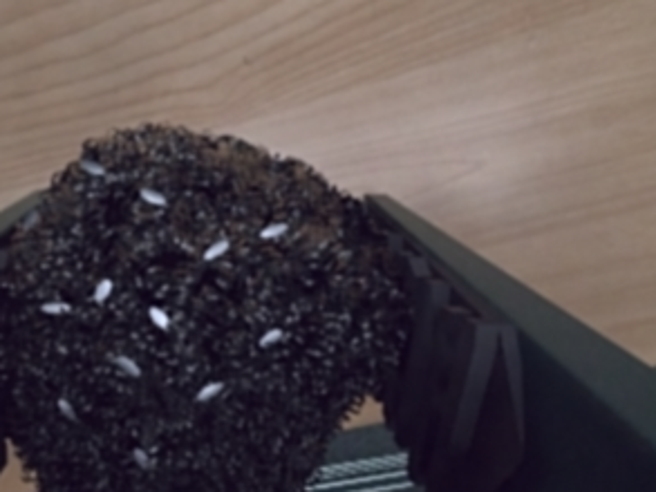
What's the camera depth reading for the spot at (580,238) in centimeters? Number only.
24.8
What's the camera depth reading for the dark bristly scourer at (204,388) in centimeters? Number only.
4.0
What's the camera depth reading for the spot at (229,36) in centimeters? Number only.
17.2
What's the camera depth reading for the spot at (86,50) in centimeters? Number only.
15.9
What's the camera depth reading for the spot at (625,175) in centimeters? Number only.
23.9
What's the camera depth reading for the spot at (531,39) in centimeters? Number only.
20.4
